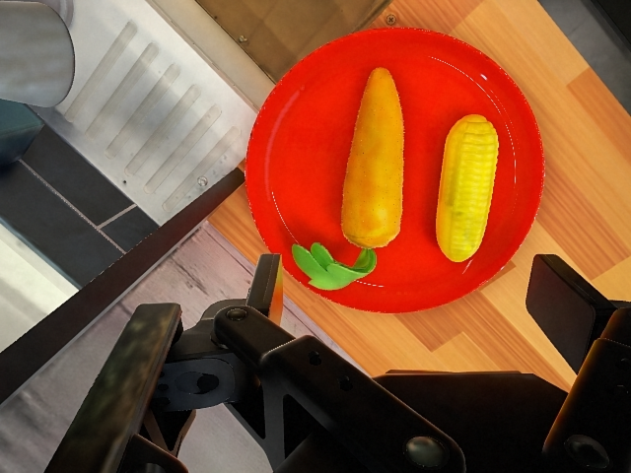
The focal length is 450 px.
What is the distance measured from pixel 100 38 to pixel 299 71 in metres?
0.137

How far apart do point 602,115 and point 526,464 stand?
0.261 m

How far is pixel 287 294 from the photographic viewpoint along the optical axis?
35.0 cm

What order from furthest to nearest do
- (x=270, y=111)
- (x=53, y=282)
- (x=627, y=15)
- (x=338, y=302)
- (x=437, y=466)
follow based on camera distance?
(x=627, y=15)
(x=338, y=302)
(x=270, y=111)
(x=53, y=282)
(x=437, y=466)

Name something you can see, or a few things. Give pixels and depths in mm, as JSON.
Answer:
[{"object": "yellow corn", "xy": [474, 172], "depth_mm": 258}, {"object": "toy vegetable", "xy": [366, 169], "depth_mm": 265}]

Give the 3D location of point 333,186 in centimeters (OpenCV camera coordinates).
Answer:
(1.2, -3.4, 30.7)

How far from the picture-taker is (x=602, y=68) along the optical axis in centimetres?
75.3

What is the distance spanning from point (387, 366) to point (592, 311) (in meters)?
0.255

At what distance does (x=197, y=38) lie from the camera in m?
0.312

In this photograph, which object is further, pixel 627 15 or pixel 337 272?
pixel 627 15

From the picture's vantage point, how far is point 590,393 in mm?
81

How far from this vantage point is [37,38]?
0.159m

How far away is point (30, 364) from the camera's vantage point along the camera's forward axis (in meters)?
0.140

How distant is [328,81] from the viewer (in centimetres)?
28.2

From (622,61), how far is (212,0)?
0.702 metres

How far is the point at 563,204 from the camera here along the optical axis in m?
0.292

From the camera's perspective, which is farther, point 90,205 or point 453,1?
point 90,205

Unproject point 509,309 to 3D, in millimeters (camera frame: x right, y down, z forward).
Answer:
(139, 53, 326)
